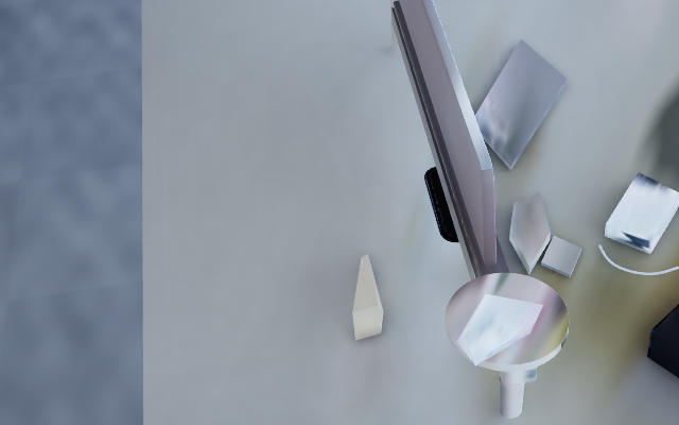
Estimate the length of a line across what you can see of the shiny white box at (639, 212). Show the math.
Real span ~ 9.5 cm
Edges: (619, 200), (665, 228)
Span in the image = sqrt((665 - 619)**2 + (228 - 200)**2) = 54 px
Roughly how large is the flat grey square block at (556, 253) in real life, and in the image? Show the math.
Real span ~ 5.8 cm
Edges: (546, 249), (575, 262)
Span in the image = sqrt((575 - 546)**2 + (262 - 249)**2) = 32 px
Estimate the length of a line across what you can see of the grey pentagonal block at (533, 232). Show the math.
Real span ~ 7.4 cm
Edges: (509, 239), (549, 228)
Span in the image = sqrt((549 - 509)**2 + (239 - 228)**2) = 41 px
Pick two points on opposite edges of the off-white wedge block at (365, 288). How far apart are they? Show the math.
Real span ~ 13.9 cm
Edges: (362, 257), (370, 336)
Span in the image = sqrt((370 - 362)**2 + (336 - 257)**2) = 79 px
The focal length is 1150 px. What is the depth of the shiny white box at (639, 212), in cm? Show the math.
Depth = focal length * real span / span in the image = 1150 * 9.5 / 54 = 202.3 cm
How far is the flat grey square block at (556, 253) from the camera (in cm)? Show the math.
Depth = focal length * real span / span in the image = 1150 * 5.8 / 32 = 208.4 cm
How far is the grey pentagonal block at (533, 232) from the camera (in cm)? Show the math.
Depth = focal length * real span / span in the image = 1150 * 7.4 / 41 = 207.6 cm
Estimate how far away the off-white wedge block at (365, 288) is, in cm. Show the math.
Depth = focal length * real span / span in the image = 1150 * 13.9 / 79 = 202.3 cm
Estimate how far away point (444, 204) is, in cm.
215.5
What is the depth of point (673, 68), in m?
2.407
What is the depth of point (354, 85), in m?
2.448
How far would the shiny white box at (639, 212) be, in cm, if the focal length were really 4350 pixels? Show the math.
Depth = focal length * real span / span in the image = 4350 * 9.5 / 54 = 765.3 cm
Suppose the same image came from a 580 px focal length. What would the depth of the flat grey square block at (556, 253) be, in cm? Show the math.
Depth = focal length * real span / span in the image = 580 * 5.8 / 32 = 105.1 cm
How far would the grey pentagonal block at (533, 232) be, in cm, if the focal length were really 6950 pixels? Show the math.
Depth = focal length * real span / span in the image = 6950 * 7.4 / 41 = 1254.4 cm
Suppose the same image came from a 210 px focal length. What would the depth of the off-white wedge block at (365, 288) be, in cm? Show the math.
Depth = focal length * real span / span in the image = 210 * 13.9 / 79 = 36.9 cm
